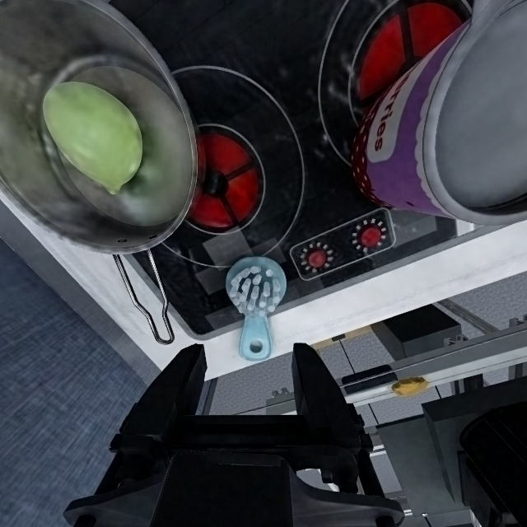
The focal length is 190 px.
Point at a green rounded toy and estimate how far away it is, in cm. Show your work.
Position in the image: (96, 138)
Endpoints: (67, 159), (119, 101)
Size in the image = √((119 − 67)² + (159 − 101)²) = 78 px
Physical size ≈ 3.4 cm
Distance from the camera = focal length × physical size ÷ size in the image = 190 × 3.4 ÷ 78 = 8.3 cm
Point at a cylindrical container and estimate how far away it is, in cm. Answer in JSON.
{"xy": [393, 129], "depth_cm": 6.9}
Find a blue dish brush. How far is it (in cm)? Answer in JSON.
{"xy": [261, 277], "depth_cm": 12.4}
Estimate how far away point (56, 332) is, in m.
0.18
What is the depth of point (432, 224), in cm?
12.0
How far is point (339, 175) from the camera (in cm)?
11.0
